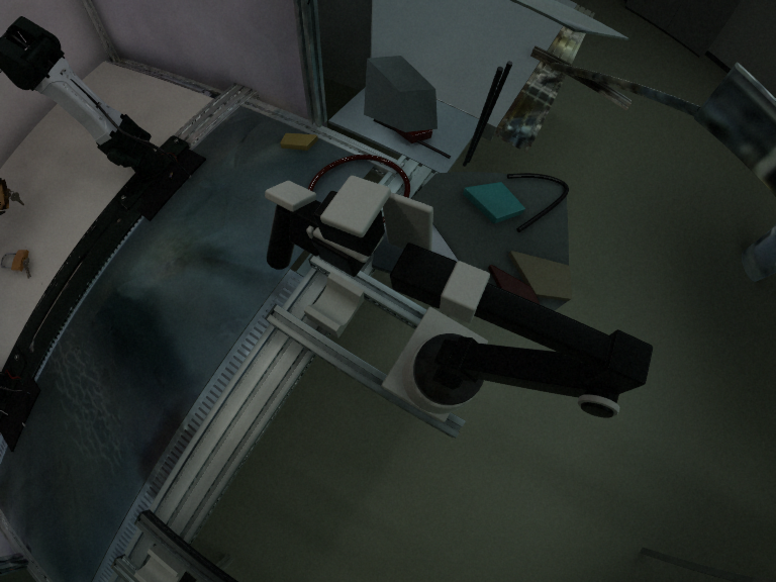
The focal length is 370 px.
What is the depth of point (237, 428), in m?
0.511
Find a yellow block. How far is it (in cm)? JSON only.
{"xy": [291, 141], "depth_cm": 69.0}
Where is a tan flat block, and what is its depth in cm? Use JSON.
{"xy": [546, 275], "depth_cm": 61.6}
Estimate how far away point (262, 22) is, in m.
0.562
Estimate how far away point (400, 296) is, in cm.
57.0
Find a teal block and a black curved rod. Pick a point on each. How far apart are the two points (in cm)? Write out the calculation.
Teal block: pixel (493, 207), depth ≈ 65.2 cm
Black curved rod: pixel (559, 181), depth ≈ 70.6 cm
Difference in the image plane ≈ 19.0 cm
Depth difference = 70.6 − 65.2 = 5.4 cm
Distance = √(difference in the image plane² + depth difference²) = √(19.0² + 5.4²) = 19.8 cm
